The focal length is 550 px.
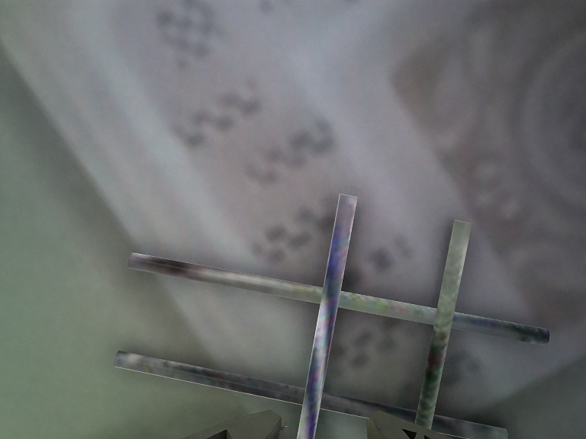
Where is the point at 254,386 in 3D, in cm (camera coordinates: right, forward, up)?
(-1.1, 15.4, -4.7)

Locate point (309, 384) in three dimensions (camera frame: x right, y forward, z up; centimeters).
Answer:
(0.4, 14.9, -4.5)

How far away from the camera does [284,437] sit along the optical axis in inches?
4.46

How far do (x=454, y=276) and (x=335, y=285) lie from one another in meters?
0.03

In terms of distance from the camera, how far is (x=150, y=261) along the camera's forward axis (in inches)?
5.97

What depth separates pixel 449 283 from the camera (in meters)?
0.14

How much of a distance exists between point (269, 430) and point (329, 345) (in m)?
0.05

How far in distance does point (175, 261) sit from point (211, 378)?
35 millimetres

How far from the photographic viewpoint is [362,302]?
149 millimetres

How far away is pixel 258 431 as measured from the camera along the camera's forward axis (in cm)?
10.4

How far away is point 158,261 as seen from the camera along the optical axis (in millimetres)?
152

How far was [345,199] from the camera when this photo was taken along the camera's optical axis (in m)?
0.14

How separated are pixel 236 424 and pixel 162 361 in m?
0.06

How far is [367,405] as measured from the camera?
15.4 cm

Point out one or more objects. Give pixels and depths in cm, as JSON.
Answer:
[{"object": "thin rod", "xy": [425, 405], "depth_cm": 14.7}]
